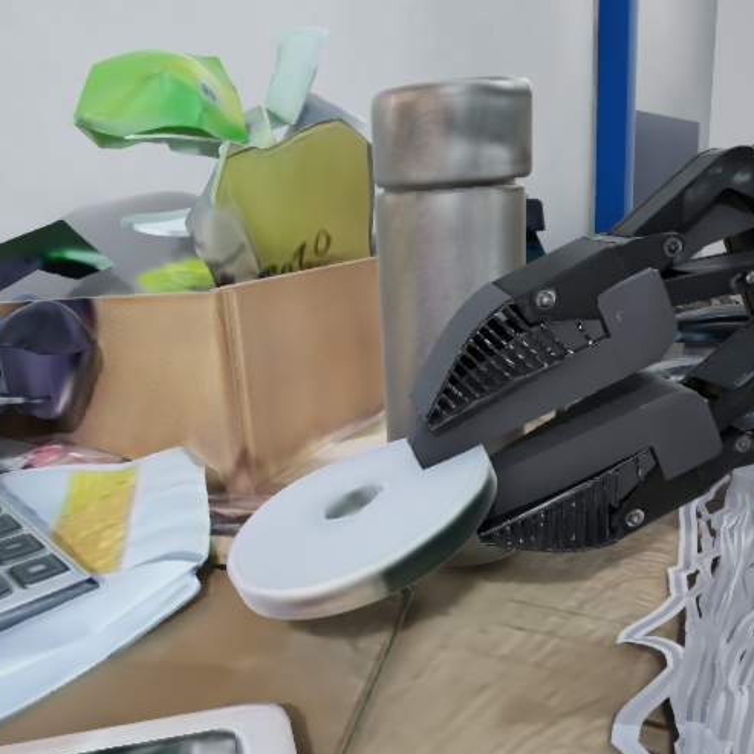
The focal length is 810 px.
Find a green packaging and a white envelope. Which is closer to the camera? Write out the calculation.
Green packaging: pixel (199, 87), depth ≈ 42.5 cm
White envelope: pixel (162, 508), depth ≈ 37.3 cm
Comparison: 37.3 < 42.5
Closer to the camera: white envelope
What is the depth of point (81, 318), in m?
0.464
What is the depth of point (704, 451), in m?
0.249
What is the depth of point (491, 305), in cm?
23.4
